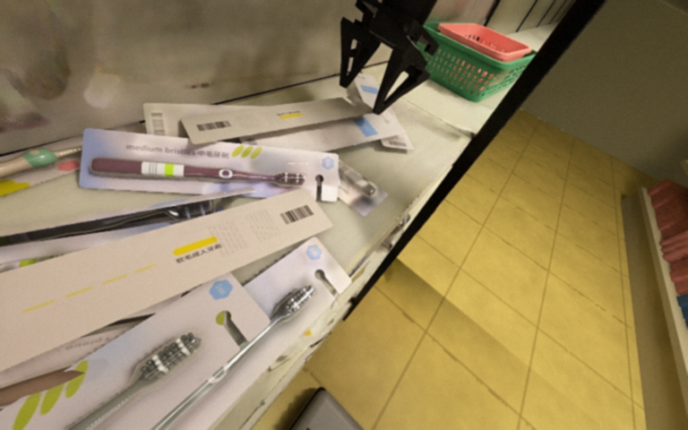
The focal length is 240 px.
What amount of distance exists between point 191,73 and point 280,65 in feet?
0.466

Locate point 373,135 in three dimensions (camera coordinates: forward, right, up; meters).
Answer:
(0.340, 0.041, 0.113)

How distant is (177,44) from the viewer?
0.876ft

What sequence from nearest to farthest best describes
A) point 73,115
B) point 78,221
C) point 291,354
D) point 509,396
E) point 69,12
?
point 78,221, point 69,12, point 73,115, point 291,354, point 509,396

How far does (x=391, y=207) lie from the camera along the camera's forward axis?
0.289 m

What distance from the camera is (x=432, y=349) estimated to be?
137.2 centimetres

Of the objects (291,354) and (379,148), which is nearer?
(379,148)

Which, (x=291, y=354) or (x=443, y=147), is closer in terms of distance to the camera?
(x=443, y=147)

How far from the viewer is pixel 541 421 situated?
1272mm

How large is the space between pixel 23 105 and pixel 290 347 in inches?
21.00

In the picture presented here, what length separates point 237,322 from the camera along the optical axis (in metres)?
0.160

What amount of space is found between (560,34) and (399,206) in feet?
1.064

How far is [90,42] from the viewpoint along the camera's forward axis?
21.8cm

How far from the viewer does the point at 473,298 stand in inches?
64.76

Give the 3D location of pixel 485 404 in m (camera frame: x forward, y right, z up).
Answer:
(1.262, 0.751, -1.003)

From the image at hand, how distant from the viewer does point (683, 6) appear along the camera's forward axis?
0.558 ft

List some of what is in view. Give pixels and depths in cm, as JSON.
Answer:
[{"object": "toothbrush packet", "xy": [296, 288], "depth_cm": 19.4}]

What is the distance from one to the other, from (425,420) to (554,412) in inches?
30.65
